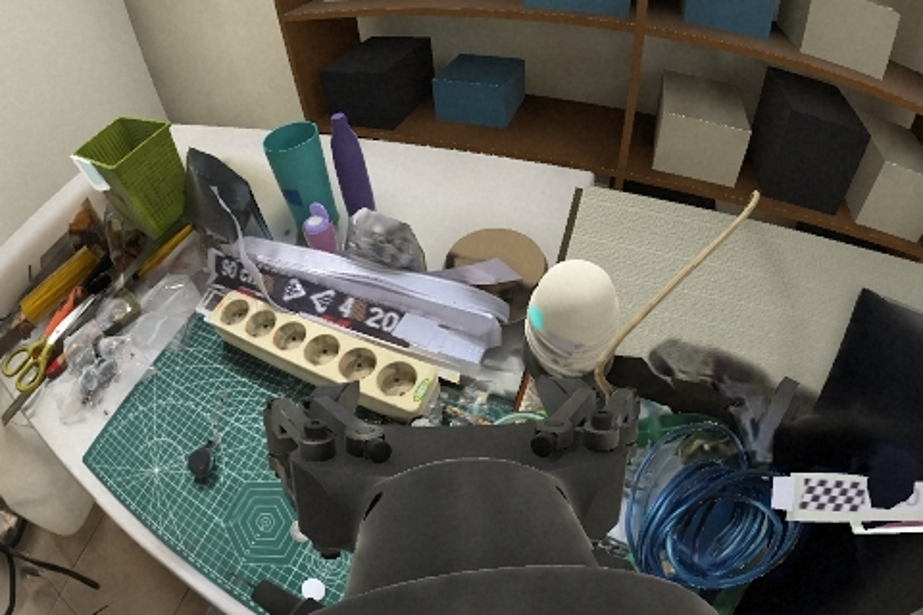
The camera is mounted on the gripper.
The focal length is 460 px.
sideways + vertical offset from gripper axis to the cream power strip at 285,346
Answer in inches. 6.8 left and 1.5 down
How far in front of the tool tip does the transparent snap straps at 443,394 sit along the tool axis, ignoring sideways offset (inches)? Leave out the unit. 7.2
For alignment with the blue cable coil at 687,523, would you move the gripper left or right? right
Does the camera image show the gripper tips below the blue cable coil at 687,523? no
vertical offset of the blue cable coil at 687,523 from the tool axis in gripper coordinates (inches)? 5.5 down
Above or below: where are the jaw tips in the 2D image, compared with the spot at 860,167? below
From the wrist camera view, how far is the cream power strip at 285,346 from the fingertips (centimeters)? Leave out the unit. 31.3
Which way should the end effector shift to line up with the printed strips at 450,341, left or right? right
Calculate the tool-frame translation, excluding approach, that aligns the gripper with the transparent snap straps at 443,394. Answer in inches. 0.1 right and 2.6 down
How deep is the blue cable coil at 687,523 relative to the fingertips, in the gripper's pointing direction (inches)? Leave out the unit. 1.5
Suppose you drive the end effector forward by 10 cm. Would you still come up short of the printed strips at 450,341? yes
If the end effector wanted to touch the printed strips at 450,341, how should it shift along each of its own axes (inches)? 0.4 right, 0.9 down and 9.0 forward
